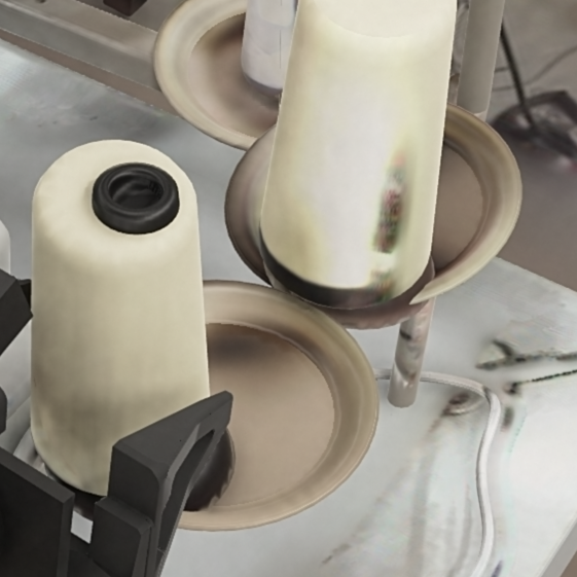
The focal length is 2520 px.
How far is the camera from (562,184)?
8.168ft

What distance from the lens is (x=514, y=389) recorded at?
1274mm

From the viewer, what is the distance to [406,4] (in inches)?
36.65

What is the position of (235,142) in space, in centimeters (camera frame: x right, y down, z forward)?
(-2.4, -6.6, 113.3)

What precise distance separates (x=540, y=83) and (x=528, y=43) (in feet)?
0.208

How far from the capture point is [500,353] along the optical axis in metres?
1.291

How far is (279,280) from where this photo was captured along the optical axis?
3.315 ft

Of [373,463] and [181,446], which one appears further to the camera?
[373,463]

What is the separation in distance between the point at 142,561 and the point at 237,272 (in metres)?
0.490

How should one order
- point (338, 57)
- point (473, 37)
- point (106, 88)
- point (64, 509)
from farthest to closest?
point (106, 88)
point (473, 37)
point (338, 57)
point (64, 509)

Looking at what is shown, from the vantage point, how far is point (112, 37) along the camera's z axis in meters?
1.215

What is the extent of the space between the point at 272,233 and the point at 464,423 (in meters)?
0.284

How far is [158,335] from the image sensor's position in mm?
882

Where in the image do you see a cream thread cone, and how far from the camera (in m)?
(332, 168), 0.959 m

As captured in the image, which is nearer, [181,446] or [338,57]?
[181,446]

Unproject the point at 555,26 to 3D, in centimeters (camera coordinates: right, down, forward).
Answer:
(28.3, -27.8, 265.8)

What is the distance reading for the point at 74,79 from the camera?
141.8 centimetres

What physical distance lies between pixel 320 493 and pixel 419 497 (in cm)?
28.5
